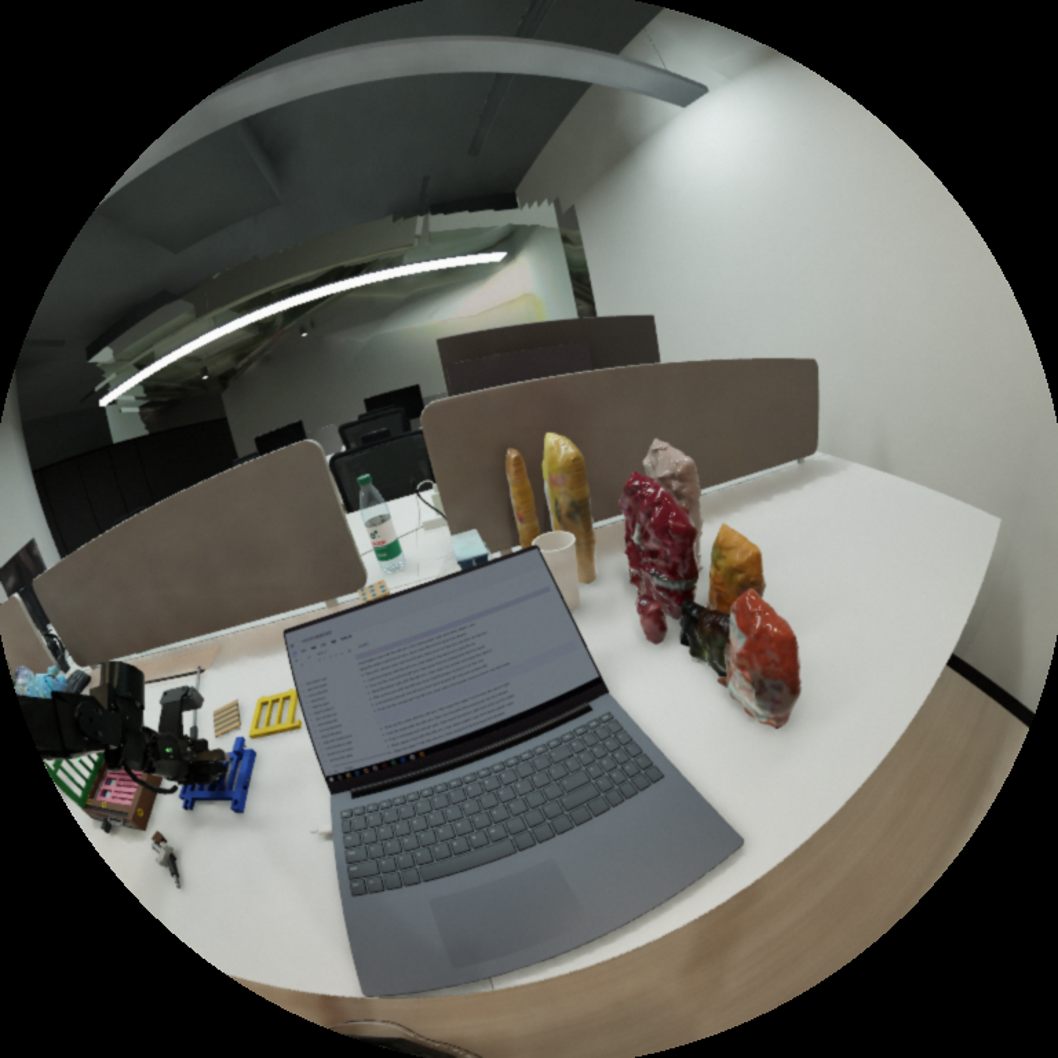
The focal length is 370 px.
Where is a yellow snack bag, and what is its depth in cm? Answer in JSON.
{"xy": [562, 514], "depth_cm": 59.7}
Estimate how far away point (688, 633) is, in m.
0.441
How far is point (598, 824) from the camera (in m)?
0.254
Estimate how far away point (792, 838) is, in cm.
18.7
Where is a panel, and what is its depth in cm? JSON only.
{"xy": [254, 728], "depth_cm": 39.2}
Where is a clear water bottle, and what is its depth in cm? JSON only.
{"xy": [378, 524], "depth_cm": 75.3}
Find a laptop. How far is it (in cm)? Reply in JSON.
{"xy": [503, 853], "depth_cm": 23.8}
